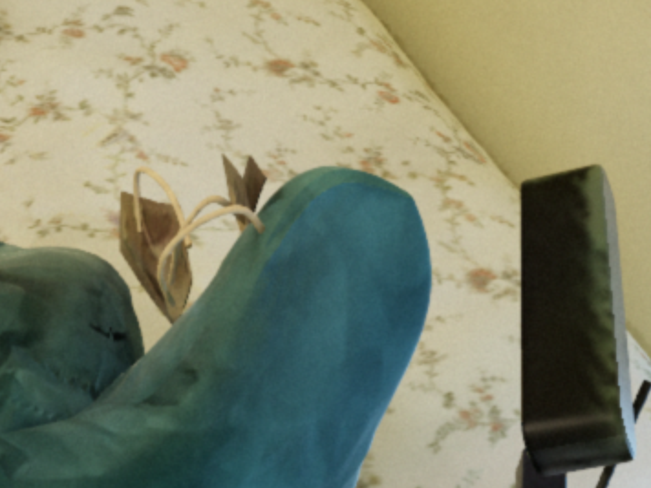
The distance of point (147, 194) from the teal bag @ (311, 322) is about 54 cm.
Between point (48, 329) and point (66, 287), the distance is 5 cm.
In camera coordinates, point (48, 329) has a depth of 93 cm.
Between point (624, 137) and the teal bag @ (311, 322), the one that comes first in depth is the teal bag @ (311, 322).
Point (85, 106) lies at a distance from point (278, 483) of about 67 cm.
